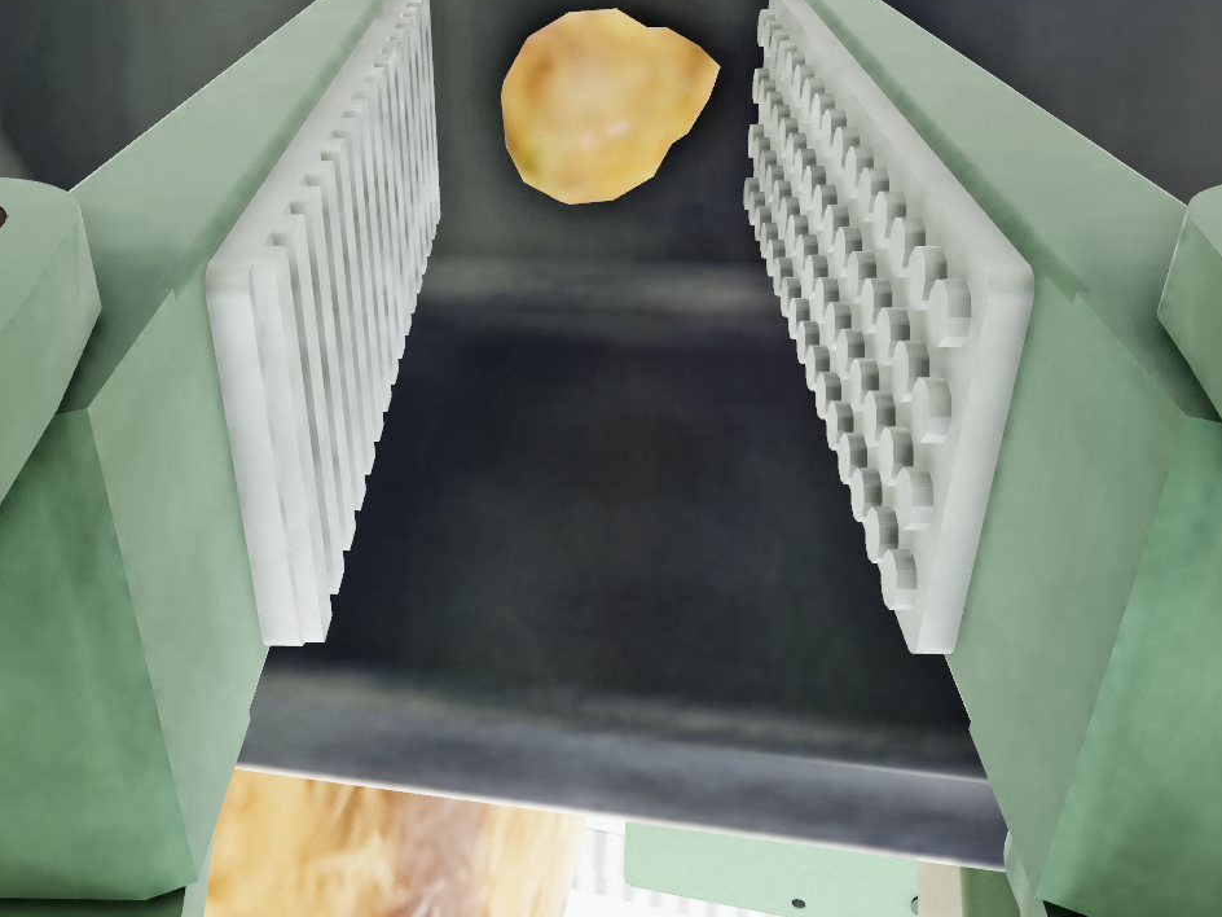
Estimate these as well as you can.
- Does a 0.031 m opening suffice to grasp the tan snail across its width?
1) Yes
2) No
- 1
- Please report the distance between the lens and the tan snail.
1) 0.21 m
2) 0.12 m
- 2
